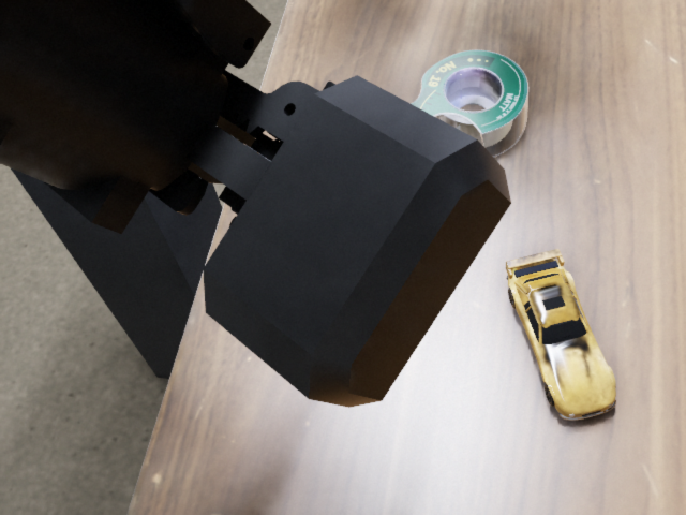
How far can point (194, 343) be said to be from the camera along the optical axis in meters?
0.410

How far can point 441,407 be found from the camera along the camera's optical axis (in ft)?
1.249

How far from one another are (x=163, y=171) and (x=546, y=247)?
0.852 ft

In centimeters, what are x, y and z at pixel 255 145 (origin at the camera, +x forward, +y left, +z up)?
(20.7, 2.1, 2.7)

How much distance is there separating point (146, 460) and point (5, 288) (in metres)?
1.218

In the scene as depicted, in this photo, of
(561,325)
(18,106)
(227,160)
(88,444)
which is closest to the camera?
(18,106)

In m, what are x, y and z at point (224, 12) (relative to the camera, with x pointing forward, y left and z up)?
(0.185, 0.025, 0.053)

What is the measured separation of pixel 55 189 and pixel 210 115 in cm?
4.1

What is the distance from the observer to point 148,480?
37.7 cm

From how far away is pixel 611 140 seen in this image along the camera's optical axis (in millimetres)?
447

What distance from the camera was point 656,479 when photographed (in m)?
0.355

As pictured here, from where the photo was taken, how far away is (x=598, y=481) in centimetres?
35.7

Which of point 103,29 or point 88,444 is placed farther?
point 88,444

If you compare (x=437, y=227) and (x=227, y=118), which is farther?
(x=227, y=118)

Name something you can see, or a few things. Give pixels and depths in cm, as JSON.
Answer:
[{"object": "yellow toy car", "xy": [569, 378], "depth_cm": 36.9}]

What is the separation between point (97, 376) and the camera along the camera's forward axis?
1387 millimetres

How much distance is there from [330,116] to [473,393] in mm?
232

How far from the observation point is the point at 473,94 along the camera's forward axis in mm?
470
